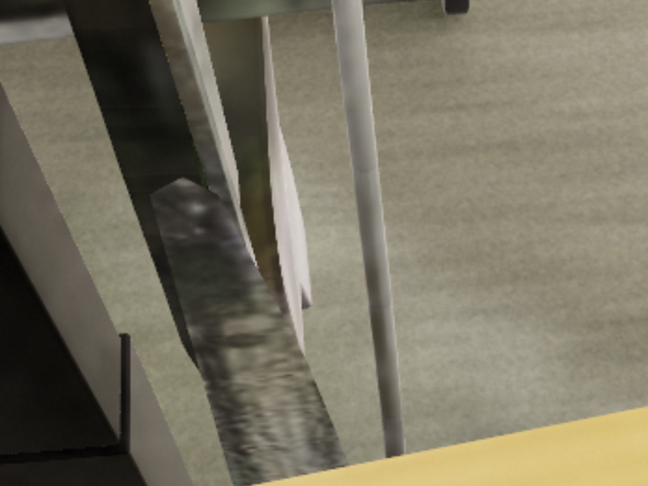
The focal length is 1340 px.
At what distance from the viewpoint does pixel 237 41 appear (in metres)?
0.273

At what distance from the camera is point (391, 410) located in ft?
0.907

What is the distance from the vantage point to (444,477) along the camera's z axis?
0.616 feet

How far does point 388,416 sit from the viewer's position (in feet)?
0.912

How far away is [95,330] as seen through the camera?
0.514 m

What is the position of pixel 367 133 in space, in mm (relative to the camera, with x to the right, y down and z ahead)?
(7, -18, 222)

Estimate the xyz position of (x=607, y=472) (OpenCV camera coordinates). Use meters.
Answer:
(0.040, 0.032, 0.187)

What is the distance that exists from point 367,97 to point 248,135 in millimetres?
58

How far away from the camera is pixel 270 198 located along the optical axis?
0.879 ft

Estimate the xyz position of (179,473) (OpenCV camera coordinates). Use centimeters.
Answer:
(-7.3, 11.7, 67.6)

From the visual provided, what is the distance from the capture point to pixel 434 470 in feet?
0.618

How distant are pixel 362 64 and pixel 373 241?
0.039 meters

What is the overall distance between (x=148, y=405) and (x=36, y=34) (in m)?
0.385

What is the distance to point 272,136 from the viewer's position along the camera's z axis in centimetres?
28.0

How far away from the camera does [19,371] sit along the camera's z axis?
0.475 m
